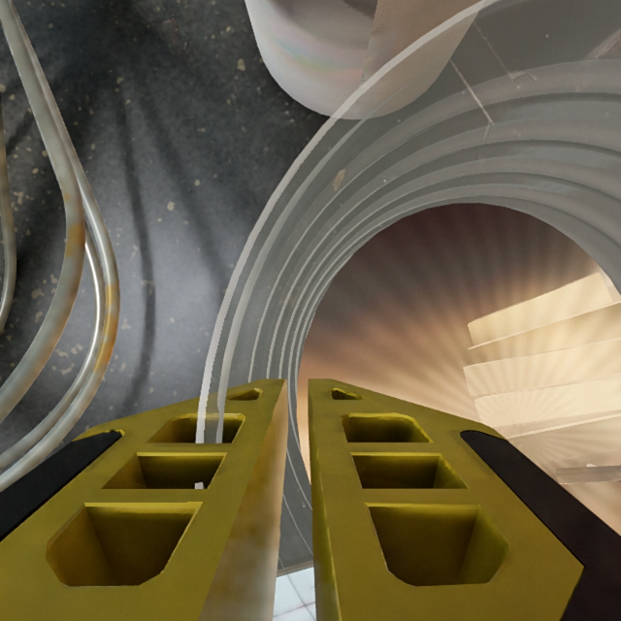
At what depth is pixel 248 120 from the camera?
9.65 inches

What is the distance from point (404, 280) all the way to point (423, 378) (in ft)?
0.105

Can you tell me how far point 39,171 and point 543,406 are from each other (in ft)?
0.945

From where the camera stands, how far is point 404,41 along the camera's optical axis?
0.549 feet

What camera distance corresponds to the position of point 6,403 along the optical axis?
10.9cm

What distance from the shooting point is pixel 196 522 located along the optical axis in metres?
0.037

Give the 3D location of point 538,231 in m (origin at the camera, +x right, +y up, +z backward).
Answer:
(0.086, 0.030, -0.156)

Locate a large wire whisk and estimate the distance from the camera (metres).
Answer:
(51, 123), 0.146 metres

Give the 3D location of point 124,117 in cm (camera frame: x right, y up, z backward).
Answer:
(-11.1, 11.5, -24.6)

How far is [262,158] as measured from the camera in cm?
24.6

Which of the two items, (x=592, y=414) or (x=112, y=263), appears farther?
(x=112, y=263)

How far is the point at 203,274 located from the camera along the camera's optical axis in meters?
0.249

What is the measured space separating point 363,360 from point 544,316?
0.061 m

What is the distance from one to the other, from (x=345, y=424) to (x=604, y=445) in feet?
0.377

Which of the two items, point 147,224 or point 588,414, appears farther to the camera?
point 147,224

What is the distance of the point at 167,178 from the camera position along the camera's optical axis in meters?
0.247

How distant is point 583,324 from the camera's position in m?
0.128
